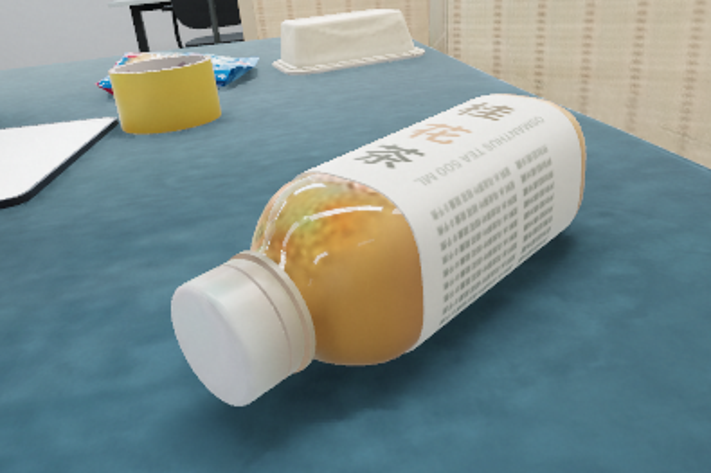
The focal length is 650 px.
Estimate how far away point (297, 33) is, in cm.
73.7
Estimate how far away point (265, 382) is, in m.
0.170
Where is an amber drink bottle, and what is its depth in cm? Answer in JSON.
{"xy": [445, 241], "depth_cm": 19.8}
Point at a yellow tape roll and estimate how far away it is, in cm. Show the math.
Location: (171, 108)
Edge pixels: (115, 104), (215, 85)
Size in pixels = sqrt((215 - 115)^2 + (104 - 85)^2) = 102 px
Actual size: about 8.4 cm
Distance from the camera = focal length * actual size / size in pixels = 650 * 8.4 / 102 = 53.5 cm
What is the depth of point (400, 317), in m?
0.190
